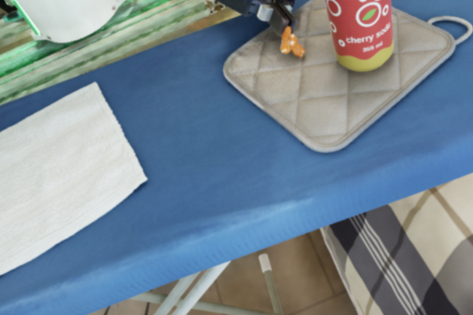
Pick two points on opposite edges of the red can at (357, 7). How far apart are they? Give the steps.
Real size ≈ 6.3 cm
Edges: (327, 9), (391, 5)
Size in pixels = √((391 - 327)² + (9 - 5)²) = 64 px
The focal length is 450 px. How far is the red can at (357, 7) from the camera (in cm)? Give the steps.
Distance = focal length × real size / size in pixels = 450 × 6.3 / 64 = 44.3 cm
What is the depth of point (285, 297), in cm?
130.5
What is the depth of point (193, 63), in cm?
60.1
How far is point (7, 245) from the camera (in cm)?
47.5
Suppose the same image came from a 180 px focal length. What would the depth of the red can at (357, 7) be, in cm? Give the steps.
Distance = focal length × real size / size in pixels = 180 × 6.3 / 64 = 17.7 cm
